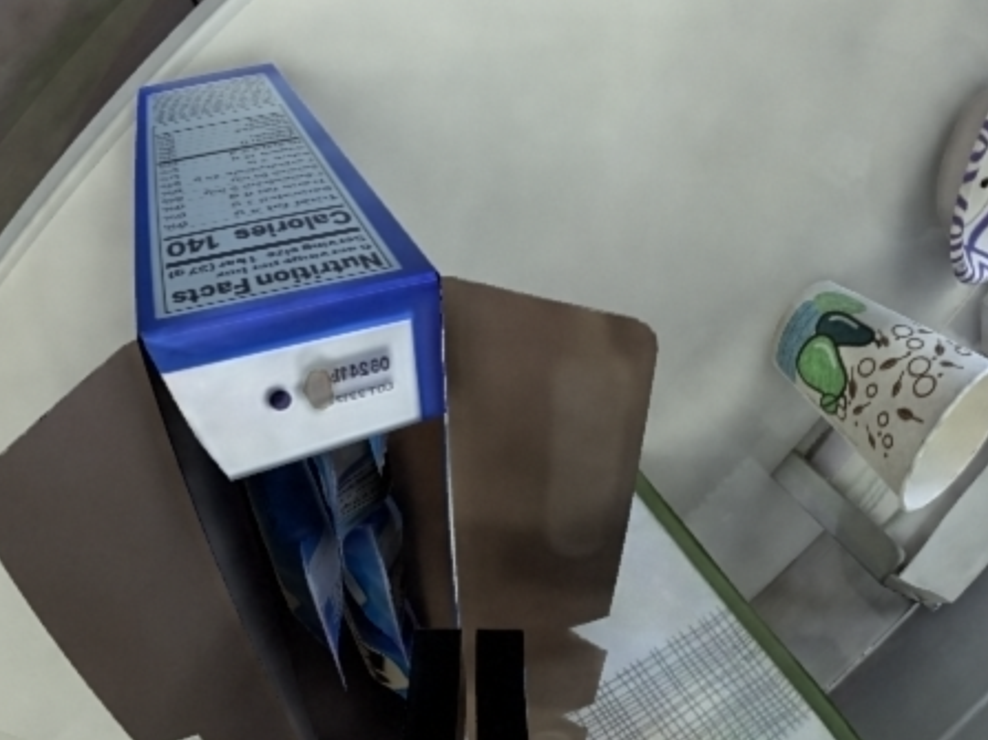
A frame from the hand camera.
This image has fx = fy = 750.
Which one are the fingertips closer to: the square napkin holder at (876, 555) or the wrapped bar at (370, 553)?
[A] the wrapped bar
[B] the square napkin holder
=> A
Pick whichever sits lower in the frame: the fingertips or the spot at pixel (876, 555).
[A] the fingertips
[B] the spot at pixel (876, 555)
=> A
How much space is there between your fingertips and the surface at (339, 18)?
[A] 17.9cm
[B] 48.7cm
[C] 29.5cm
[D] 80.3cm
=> A
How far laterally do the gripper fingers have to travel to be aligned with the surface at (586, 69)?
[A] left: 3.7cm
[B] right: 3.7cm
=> B
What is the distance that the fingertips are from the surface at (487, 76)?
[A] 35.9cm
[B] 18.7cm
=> B
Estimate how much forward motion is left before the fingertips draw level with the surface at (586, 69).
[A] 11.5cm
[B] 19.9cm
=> B
